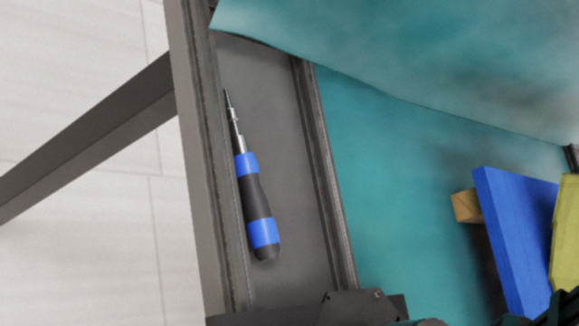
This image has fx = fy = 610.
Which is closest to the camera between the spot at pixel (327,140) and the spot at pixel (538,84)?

The spot at pixel (327,140) sits closer.

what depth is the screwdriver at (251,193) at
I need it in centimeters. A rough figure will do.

57 centimeters, roughly.

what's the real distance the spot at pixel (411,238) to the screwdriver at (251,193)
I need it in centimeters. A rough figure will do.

Roughly 29 centimeters in a straight line.

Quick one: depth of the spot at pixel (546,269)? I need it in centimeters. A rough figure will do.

I'd say 88 centimeters.

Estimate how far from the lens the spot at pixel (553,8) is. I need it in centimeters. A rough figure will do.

The camera is 78 centimeters from the spot at pixel (553,8).

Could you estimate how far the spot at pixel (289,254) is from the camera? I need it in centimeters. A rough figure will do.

It's about 61 centimeters away.

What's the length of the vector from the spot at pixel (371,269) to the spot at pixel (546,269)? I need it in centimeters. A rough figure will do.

Approximately 34 centimeters.

